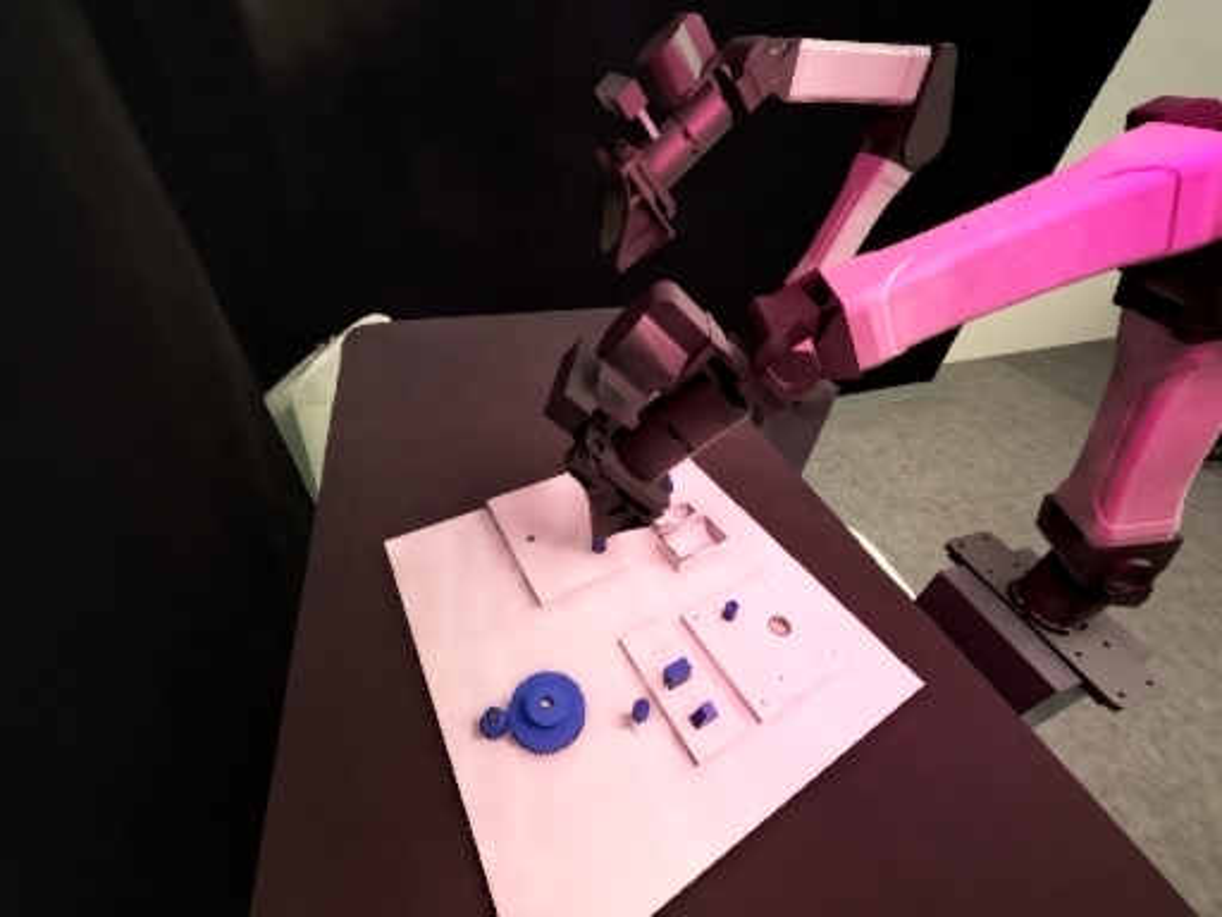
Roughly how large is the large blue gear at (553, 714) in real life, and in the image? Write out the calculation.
Actual span ≈ 6.0 cm
Opposite edges: (508, 714), (584, 714)
Span in the image = 584 − 508 = 76 px
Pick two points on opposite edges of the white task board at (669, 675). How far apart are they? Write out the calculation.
Actual span ≈ 39.0 cm
Opposite edges: (446, 744), (856, 619)
Span in the image = √((856 − 446)² + (744 − 619)²) = 429 px
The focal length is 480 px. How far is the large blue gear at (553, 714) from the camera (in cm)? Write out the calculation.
Depth = focal length × actual span ÷ span in the image = 480 × 6.0 ÷ 76 = 37.9 cm
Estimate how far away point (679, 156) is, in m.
0.56
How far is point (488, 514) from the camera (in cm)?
54.9
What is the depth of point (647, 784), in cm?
35.8
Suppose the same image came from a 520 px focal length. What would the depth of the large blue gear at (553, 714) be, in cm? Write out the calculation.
Depth = focal length × actual span ÷ span in the image = 520 × 6.0 ÷ 76 = 41.1 cm
